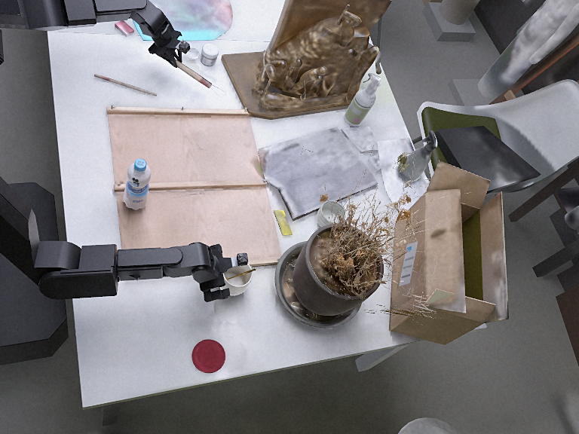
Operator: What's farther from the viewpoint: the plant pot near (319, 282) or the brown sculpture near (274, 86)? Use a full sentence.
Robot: Comparing how far the plant pot near (319, 282) and the brown sculpture near (274, 86) are from the camera, the farther is the brown sculpture.
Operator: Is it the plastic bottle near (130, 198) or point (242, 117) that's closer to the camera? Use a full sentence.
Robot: Looking at the plastic bottle near (130, 198) and point (242, 117), what sits nearer the lens is the plastic bottle near (130, 198).
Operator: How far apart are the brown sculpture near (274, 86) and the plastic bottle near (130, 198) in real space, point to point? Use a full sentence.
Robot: A string stretched from the brown sculpture near (274, 86) to the plastic bottle near (130, 198) would measure 0.70 meters.
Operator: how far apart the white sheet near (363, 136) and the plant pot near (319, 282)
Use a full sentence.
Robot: The plant pot near (319, 282) lies at a distance from the white sheet near (363, 136) of about 0.73 meters.
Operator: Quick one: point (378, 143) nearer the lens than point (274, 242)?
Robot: No.
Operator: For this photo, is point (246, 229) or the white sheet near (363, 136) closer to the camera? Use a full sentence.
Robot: Point (246, 229) and the white sheet near (363, 136) differ in depth, and the closer of them is point (246, 229).
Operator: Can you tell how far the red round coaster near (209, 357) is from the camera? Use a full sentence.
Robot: The camera's distance to the red round coaster near (209, 357) comes out to 1.51 meters.
